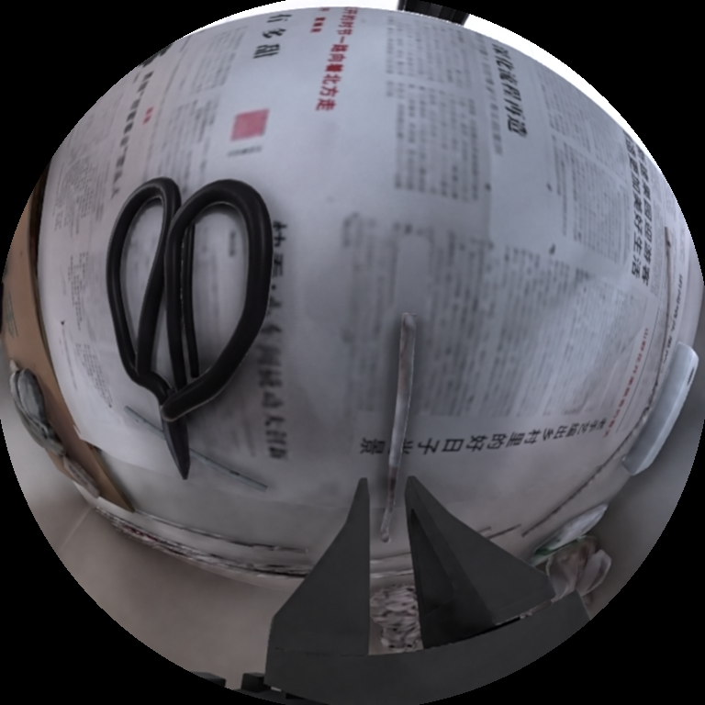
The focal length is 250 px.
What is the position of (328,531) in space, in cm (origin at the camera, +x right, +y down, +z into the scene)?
(-1.7, 12.4, 13.9)

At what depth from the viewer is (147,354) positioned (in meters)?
0.081

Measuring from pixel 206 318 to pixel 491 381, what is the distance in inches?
4.87

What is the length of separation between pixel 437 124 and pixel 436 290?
67 mm

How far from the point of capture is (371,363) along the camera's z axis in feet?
0.308

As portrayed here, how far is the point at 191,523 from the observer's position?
15.1cm

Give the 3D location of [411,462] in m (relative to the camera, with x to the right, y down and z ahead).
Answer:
(0.029, 0.054, 0.112)

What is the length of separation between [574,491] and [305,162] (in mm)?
312

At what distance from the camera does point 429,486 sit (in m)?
0.119

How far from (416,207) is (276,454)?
12.3 cm

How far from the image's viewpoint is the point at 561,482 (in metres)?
0.131

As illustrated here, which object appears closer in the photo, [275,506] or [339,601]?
[339,601]

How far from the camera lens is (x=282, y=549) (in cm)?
14.8

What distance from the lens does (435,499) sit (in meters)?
0.075

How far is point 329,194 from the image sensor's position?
0.072m

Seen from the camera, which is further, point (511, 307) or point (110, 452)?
point (110, 452)

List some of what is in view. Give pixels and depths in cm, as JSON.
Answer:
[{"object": "long thin rod", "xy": [543, 520], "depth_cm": 14.6}, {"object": "black scissors", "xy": [194, 397], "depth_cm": 8.5}]

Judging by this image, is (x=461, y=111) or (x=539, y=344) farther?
(x=539, y=344)
